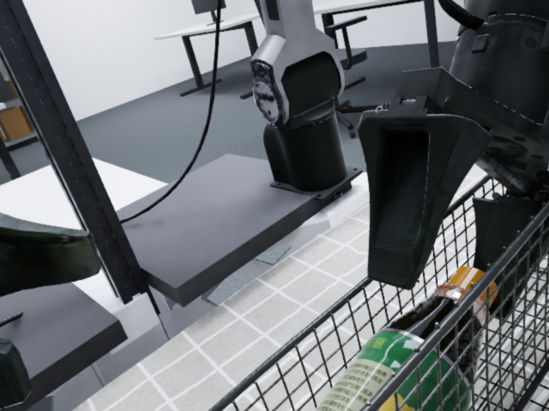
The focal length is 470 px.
The black wire rack at (486, 279) and the surface at (39, 367): which one is nearer to the camera?
the black wire rack at (486, 279)

What's the depth of the surface at (412, 191) in this frame (centimetres)? Round it. Spell it out.
twenty centimetres

what is distance of the surface at (304, 230) to the camera
[centimetres] Round it. Spell it out.
fifty-five centimetres

Tell me the distance from the camera to the surface at (29, 374). [centimetres] Round it. Spell it out.
thirty-nine centimetres

